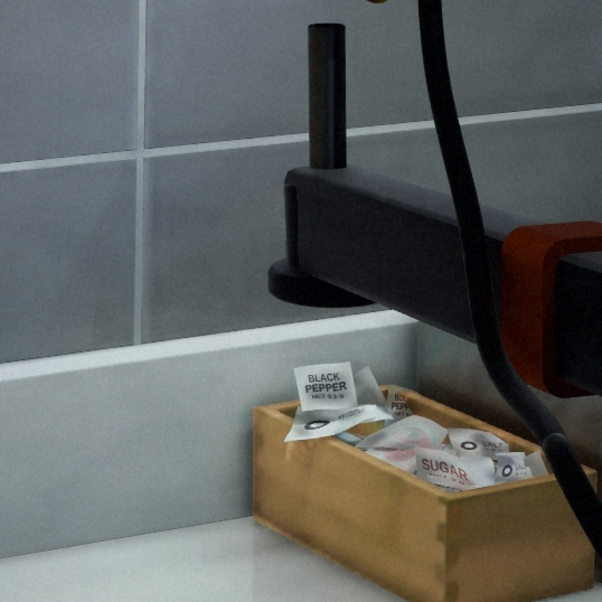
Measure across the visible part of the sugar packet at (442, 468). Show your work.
True span ≈ 2.7 cm
Edge pixels: (416, 461), (469, 475)
Span in the image = √((469 − 416)² + (475 − 461)²) = 55 px
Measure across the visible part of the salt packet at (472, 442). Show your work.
True span ≈ 3.0 cm
Edge pixels: (451, 441), (509, 446)
Span in the image = √((509 − 451)² + (446 − 441)²) = 58 px
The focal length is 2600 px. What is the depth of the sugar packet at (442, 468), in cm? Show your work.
Depth = focal length × true span ÷ span in the image = 2600 × 2.7 ÷ 55 = 127.6 cm
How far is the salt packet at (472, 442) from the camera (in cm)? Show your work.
Depth = focal length × true span ÷ span in the image = 2600 × 3.0 ÷ 58 = 134.5 cm
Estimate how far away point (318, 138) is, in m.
0.622
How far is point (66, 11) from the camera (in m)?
1.292
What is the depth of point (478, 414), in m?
1.361
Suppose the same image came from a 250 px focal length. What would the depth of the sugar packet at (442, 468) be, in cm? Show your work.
Depth = focal length × true span ÷ span in the image = 250 × 2.7 ÷ 55 = 12.3 cm
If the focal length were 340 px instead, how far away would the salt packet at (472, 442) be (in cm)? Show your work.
Depth = focal length × true span ÷ span in the image = 340 × 3.0 ÷ 58 = 17.6 cm
